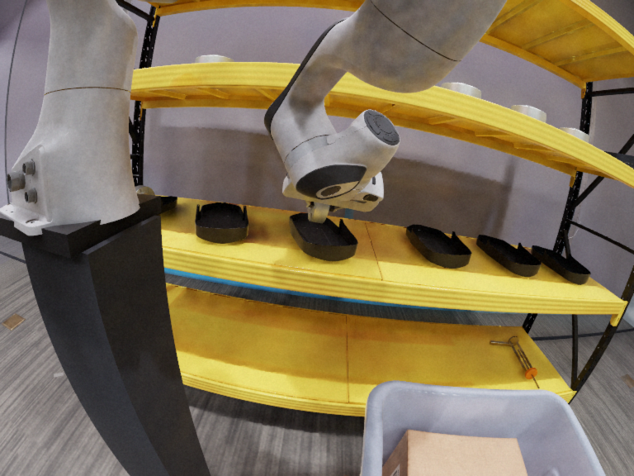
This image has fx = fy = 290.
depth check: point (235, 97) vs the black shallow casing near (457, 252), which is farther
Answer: point (235, 97)
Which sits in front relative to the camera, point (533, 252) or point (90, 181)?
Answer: point (90, 181)
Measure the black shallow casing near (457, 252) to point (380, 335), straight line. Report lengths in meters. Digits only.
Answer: 0.474
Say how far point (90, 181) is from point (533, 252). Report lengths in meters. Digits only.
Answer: 1.268
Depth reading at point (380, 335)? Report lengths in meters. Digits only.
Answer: 1.080
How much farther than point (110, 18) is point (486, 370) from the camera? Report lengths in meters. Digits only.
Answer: 0.712
